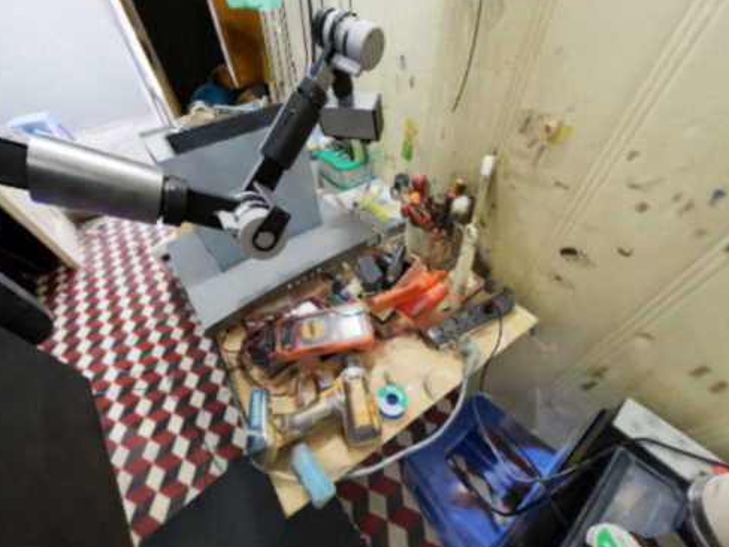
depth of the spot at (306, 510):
66.1 cm
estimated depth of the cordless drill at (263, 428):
41.8 cm
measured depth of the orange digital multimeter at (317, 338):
52.6 cm
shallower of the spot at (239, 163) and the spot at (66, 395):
the spot at (66, 395)
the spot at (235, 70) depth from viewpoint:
131.7 cm
